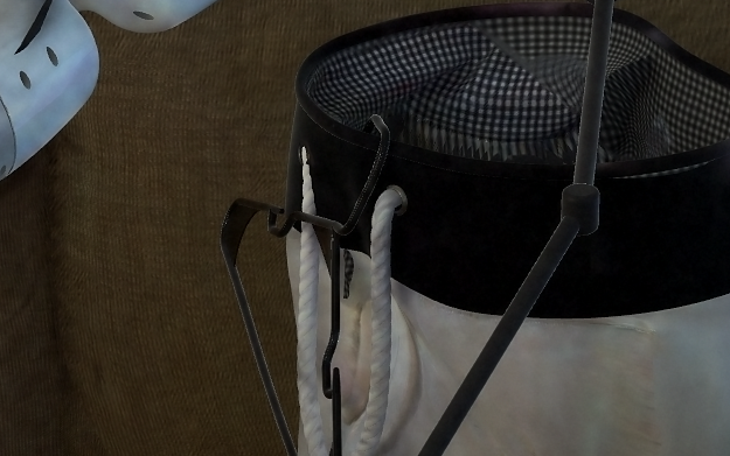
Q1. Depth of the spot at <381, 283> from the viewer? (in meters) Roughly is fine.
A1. roughly 3.9 metres

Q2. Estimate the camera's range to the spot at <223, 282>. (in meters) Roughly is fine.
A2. roughly 4.3 metres

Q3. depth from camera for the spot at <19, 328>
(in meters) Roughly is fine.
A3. roughly 4.3 metres

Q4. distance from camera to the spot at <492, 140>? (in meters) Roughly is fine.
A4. roughly 4.1 metres

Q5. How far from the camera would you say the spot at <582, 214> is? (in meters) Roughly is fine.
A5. roughly 3.4 metres

